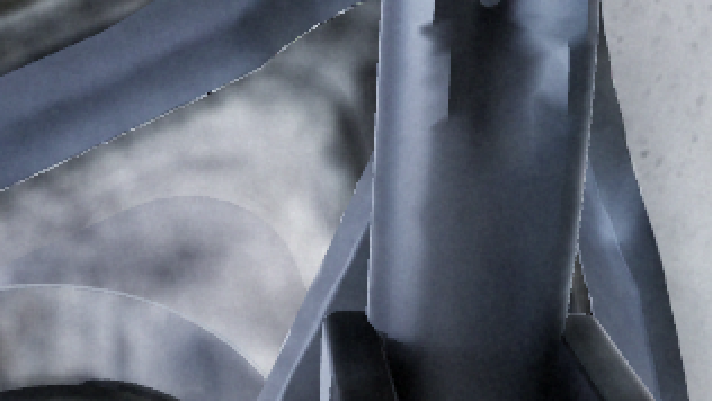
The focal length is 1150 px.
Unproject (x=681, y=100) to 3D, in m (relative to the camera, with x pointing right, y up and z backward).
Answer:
(0.073, 0.023, -0.271)

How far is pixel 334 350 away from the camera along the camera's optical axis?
0.15 meters

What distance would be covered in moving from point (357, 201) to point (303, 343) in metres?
0.03

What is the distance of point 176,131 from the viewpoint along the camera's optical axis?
257 mm

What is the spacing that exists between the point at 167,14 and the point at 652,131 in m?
0.13

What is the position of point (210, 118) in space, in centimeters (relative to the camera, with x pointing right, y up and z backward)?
(-3.3, 1.9, -25.9)

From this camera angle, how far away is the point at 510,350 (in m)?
0.16

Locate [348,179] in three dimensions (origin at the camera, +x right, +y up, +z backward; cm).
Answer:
(-0.2, 0.5, -27.3)

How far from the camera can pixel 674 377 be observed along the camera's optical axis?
0.24m

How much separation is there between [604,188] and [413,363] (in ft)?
0.27

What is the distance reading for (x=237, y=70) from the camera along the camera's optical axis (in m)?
0.18

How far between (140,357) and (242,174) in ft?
0.16

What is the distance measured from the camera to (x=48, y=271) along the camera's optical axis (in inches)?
10.22

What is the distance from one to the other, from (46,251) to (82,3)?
73 mm

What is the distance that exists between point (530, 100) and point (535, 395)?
4.1 cm

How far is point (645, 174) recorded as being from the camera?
0.28 m

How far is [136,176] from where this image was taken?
25.9 cm

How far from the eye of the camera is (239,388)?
285 millimetres

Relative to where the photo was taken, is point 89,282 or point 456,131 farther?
point 89,282
